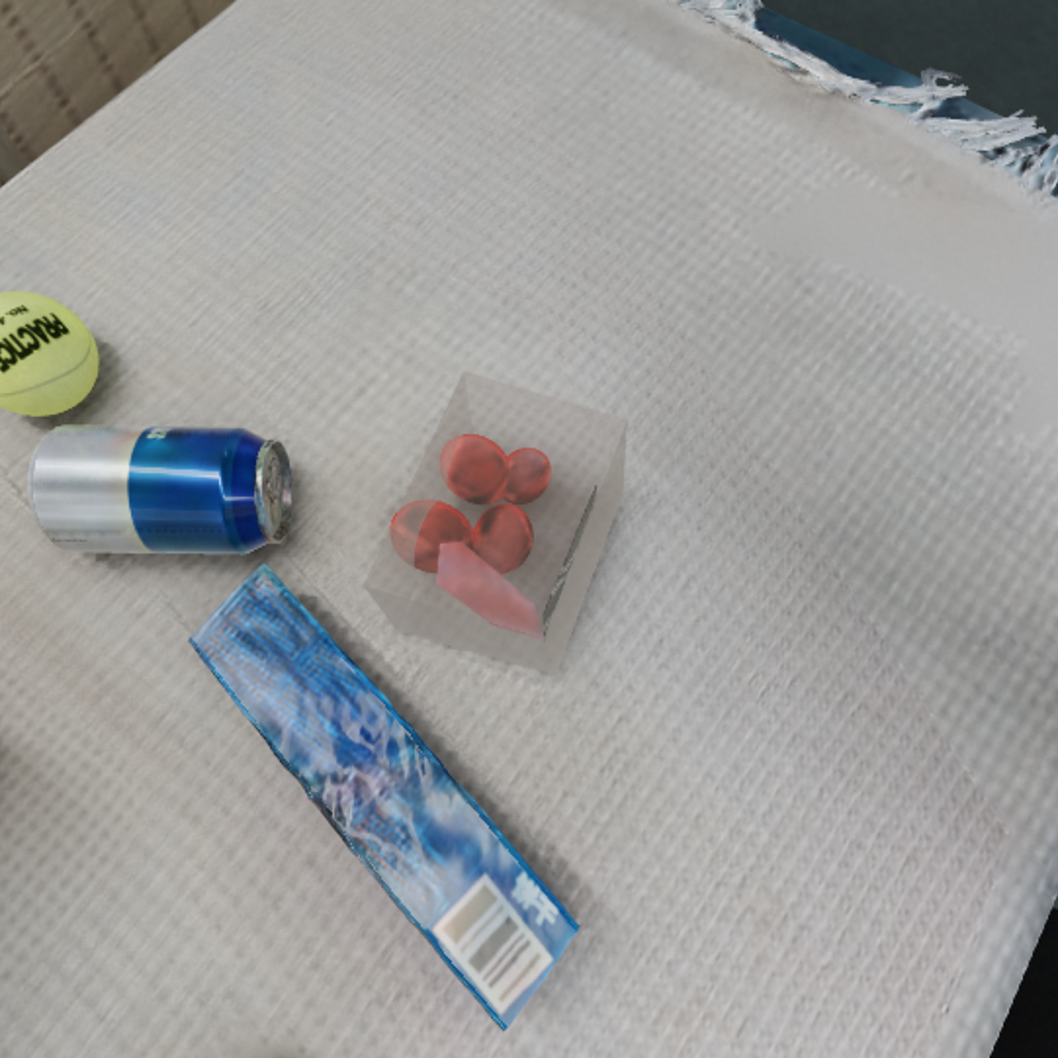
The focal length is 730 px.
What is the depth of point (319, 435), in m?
0.416
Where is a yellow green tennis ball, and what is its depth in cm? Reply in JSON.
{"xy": [38, 366], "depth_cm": 37.2}
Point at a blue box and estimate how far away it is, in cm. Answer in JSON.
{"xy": [501, 910], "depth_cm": 28.8}
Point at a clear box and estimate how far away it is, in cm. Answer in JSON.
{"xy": [466, 538], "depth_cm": 30.9}
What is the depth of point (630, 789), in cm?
35.2
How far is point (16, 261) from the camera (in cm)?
45.6
